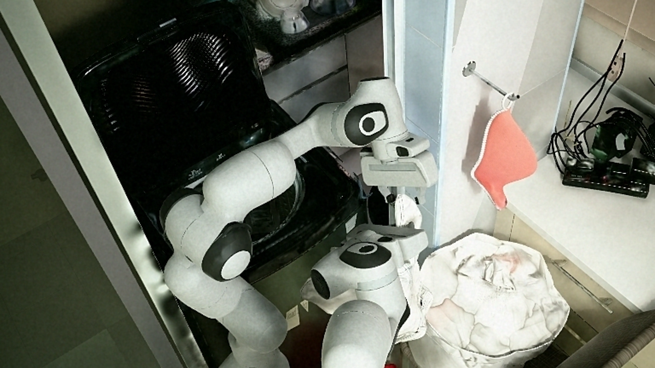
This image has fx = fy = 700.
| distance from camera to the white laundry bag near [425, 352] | 209 centimeters. |
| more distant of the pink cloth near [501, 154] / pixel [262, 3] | Pixel [262, 3]. |
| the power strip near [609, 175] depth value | 202 centimeters. |
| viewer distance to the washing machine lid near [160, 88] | 196 centimeters. |
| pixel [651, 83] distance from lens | 216 centimeters. |
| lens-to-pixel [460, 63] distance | 156 centimeters. |
